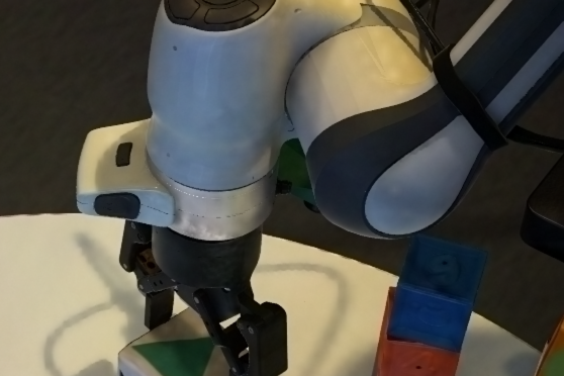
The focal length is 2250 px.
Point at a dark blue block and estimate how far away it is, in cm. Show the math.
Position in the image: (431, 288)
Endpoints: (423, 343), (449, 241)
Apparent size = √((449 - 423)² + (343 - 241)²) = 105 px
Real size ≈ 7.5 cm
Distance from the camera = focal length × real size / apparent size = 2250 × 7.5 / 105 = 160.7 cm
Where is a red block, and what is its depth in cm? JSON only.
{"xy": [405, 355], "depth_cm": 161.2}
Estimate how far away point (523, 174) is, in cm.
294.9
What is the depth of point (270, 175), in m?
1.453
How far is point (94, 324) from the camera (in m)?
1.736
